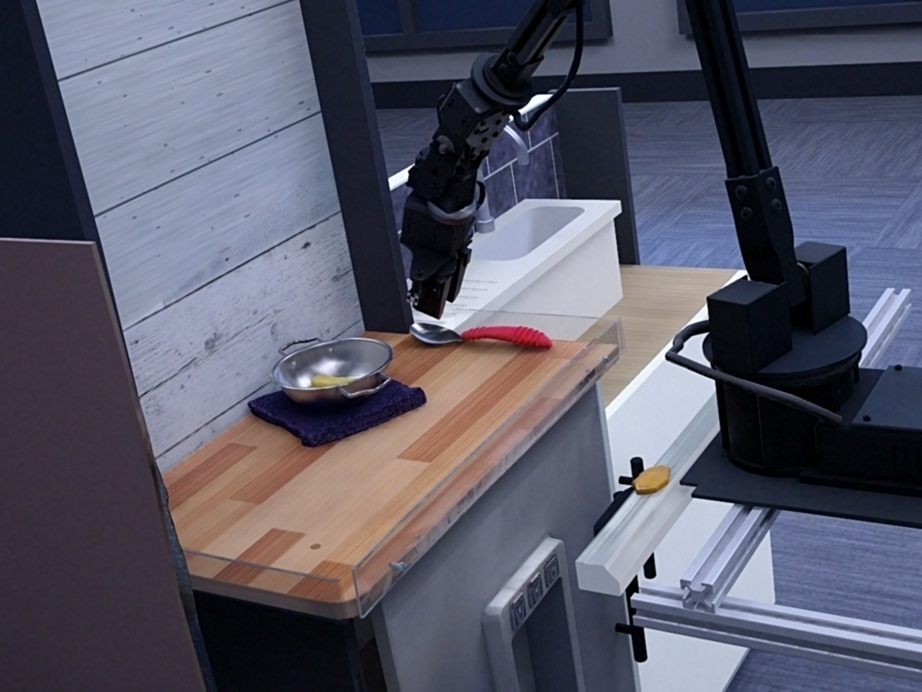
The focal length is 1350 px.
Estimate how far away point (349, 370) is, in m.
1.111
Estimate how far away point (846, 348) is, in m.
0.841
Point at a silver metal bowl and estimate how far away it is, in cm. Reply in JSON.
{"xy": [305, 361], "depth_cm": 110.8}
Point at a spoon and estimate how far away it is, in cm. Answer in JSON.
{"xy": [523, 337], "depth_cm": 113.6}
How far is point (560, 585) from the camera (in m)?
1.085
